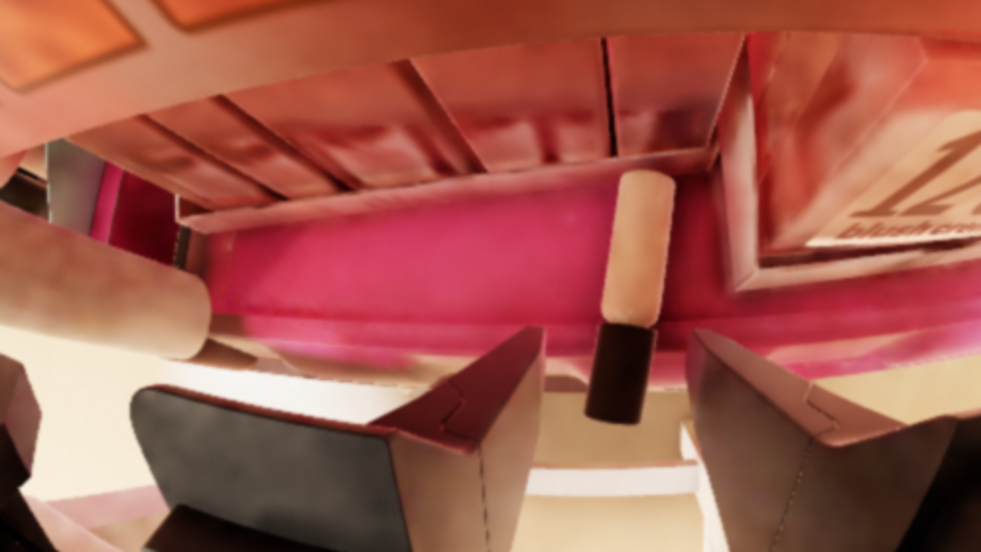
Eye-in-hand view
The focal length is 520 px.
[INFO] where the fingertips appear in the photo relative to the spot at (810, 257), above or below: Below
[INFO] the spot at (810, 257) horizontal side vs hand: Right
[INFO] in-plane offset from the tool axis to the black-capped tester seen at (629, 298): Right 0.1 inches, up 0.2 inches
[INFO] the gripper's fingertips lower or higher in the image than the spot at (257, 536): Higher
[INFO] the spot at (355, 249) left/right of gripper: Left
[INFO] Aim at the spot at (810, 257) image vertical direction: Up
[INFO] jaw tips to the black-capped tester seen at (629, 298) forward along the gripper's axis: 0.6 inches
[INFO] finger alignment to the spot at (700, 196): Right 1.0 inches, up 1.0 inches
